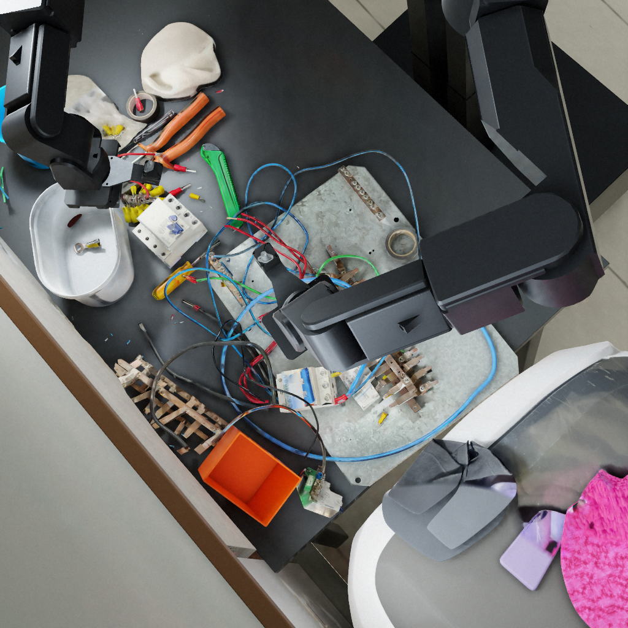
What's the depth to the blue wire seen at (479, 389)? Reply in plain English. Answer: Relative to the camera, the blue wire seen at (479, 389) sits at a depth of 1.55 metres.
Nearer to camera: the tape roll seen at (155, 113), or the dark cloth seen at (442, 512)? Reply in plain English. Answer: Of the tape roll seen at (155, 113) and the dark cloth seen at (442, 512), the camera is closer to the dark cloth.
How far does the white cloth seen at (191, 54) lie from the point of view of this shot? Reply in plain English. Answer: The camera is separated from the white cloth seen at (191, 54) by 1.74 metres.
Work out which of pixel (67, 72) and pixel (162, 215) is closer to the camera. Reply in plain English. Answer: Of pixel (67, 72) and pixel (162, 215), nearest the camera position is pixel (67, 72).
